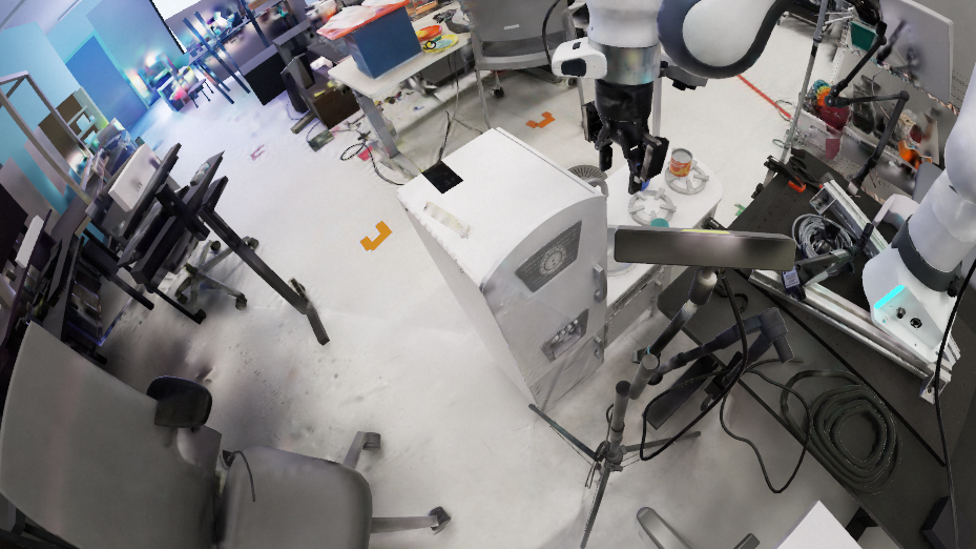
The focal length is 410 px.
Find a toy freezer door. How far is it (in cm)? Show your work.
Position in the image: (581, 364)
Endpoints: (534, 401), (604, 344)
Apparent size = sqrt((604 - 534)^2 + (401 - 344)^2) = 90 px
Physical size: about 24.5 cm
Distance from the camera = focal length * physical size / apparent size = 410 * 24.5 / 90 = 111.6 cm
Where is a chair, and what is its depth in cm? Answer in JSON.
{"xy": [242, 305], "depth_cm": 181.0}
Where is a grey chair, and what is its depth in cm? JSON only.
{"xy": [171, 507], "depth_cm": 63.9}
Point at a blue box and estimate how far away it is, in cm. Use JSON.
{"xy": [380, 43], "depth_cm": 155.7}
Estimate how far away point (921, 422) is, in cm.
39.2
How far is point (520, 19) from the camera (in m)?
1.563
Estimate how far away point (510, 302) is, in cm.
65.7
